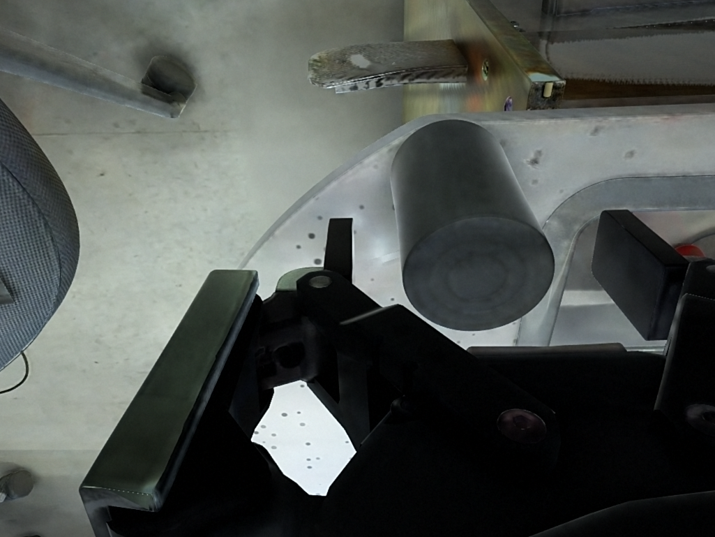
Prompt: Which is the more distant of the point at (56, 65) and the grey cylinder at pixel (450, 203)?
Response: point at (56, 65)

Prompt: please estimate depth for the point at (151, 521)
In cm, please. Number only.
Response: 7.0

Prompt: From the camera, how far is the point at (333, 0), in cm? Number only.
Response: 67.9

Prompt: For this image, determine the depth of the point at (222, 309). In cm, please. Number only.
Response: 10.4

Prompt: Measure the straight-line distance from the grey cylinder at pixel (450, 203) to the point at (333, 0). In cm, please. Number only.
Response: 62.0

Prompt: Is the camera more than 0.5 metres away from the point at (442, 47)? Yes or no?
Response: no

